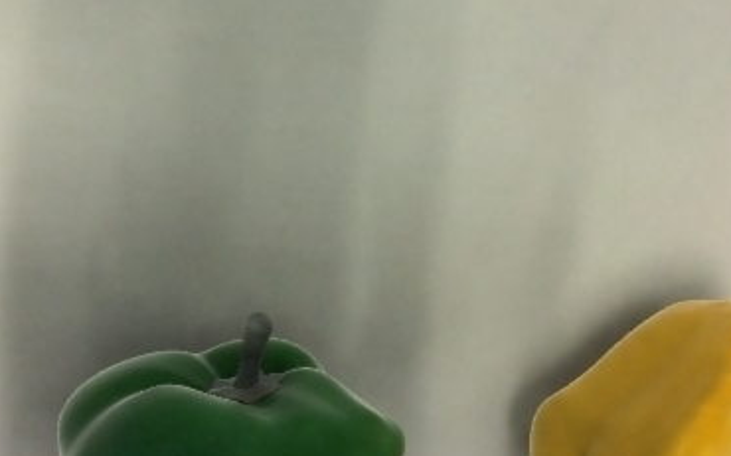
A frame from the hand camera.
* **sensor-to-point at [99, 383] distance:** 19cm
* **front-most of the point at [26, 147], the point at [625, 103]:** the point at [26, 147]
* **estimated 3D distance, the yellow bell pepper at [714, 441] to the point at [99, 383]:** 15cm
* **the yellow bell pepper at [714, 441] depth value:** 22cm
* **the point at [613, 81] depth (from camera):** 29cm
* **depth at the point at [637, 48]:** 29cm
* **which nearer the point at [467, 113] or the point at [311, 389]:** the point at [311, 389]
